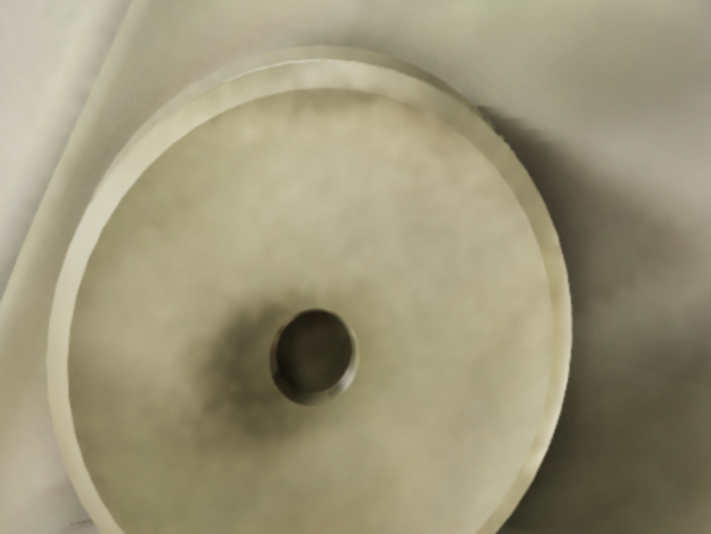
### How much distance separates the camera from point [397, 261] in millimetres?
87 millimetres, roughly.

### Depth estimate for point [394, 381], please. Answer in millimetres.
Estimated at 88 millimetres.

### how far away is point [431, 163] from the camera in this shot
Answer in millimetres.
Point [431, 163] sits about 87 millimetres away.

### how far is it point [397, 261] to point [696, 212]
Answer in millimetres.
Roughly 42 millimetres in a straight line.

